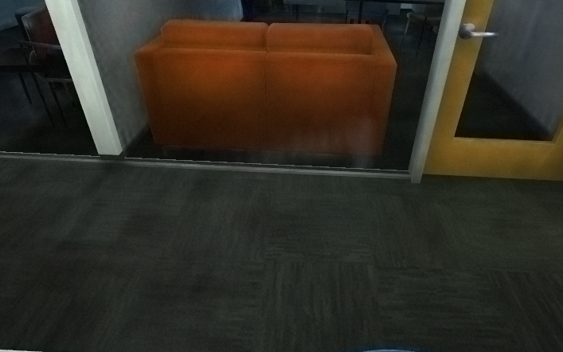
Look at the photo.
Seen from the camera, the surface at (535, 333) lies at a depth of 1.38m.
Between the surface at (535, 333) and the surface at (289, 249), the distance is 1.05m.
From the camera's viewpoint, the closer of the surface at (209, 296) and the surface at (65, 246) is the surface at (209, 296).
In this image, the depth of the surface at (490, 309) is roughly 1.47m.
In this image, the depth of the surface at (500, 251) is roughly 1.70m.
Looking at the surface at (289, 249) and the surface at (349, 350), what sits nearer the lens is the surface at (349, 350).
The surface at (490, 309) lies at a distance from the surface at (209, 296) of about 1.16m.
